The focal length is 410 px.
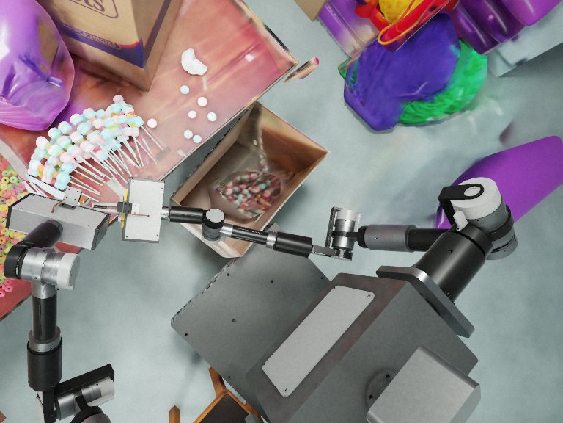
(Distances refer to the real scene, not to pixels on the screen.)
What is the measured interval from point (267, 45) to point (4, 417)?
130.3 cm

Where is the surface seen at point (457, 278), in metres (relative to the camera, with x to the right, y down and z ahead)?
(0.313, 0.119, 0.724)

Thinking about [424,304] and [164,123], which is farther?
[164,123]

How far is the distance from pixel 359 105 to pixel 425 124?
1.413ft

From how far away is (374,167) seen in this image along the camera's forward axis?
6.608 feet

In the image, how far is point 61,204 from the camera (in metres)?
0.780

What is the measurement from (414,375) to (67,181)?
94.1 centimetres

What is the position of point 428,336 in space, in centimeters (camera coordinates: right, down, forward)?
(23.2, 19.8, 64.5)

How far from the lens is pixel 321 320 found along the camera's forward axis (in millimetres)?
762

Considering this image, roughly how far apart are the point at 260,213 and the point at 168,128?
27.97 inches

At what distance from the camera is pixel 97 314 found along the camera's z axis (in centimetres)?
163.8

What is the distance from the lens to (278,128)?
58.18 inches

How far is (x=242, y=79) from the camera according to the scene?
3.971 ft

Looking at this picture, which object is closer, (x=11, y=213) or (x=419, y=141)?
(x=11, y=213)

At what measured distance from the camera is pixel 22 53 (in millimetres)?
762

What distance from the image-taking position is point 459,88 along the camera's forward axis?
1993 millimetres

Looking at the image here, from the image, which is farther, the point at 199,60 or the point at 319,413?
the point at 199,60
